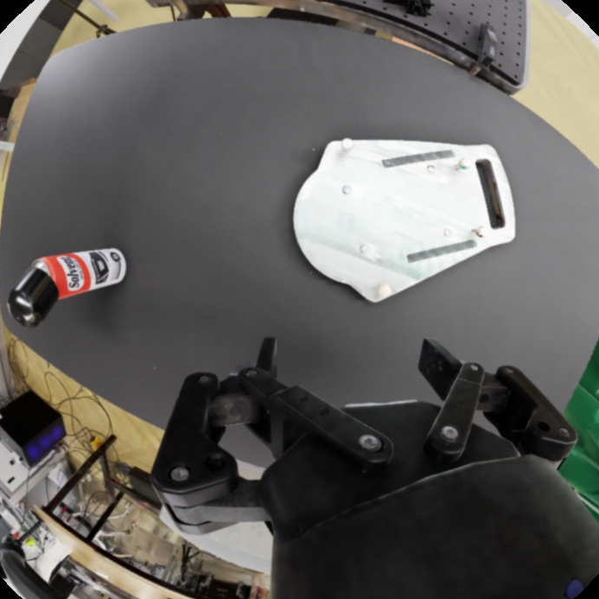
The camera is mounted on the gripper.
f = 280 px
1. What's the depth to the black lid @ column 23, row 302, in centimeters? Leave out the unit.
17.5
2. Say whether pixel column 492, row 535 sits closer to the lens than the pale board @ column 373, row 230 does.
Yes.
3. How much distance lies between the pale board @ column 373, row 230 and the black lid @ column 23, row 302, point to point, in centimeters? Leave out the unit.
37.7
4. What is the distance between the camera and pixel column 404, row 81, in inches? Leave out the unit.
10.4
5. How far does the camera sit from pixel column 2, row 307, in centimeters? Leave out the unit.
41.0
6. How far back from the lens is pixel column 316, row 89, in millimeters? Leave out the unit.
278
